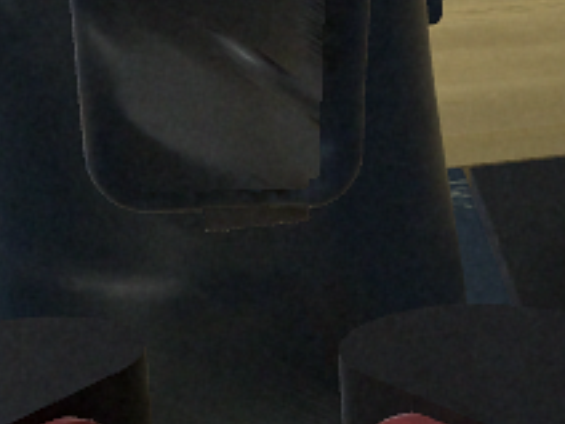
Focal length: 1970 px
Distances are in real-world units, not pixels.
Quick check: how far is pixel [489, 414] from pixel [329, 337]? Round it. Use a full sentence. The distance separating pixel [489, 414] and pixel [329, 337] is roughly 0.11 meters.
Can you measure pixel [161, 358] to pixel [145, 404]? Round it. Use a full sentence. distance from pixel [161, 358] to pixel [145, 404] is roughly 0.07 meters
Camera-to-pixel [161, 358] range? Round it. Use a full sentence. Relative to the camera, pixel [161, 358] sits at a depth of 0.28 meters.
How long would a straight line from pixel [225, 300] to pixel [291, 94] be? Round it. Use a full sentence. The distance from pixel [225, 300] to pixel [291, 94] is 0.04 meters.
